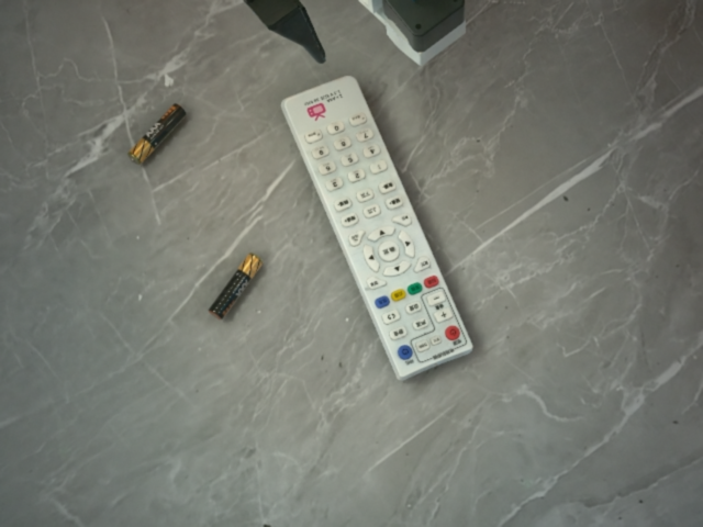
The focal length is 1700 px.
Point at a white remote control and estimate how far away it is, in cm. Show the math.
Position in the image: (400, 303)
Opposite edges: (317, 86), (436, 365)
Size in the image = √((436 − 317)² + (365 − 86)²) = 303 px
True size ≈ 18.2 cm
Depth = focal length × true size ÷ size in the image = 1700 × 18.2 ÷ 303 = 102.1 cm
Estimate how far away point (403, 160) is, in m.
1.034
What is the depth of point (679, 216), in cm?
103.9
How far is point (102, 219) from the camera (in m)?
1.009
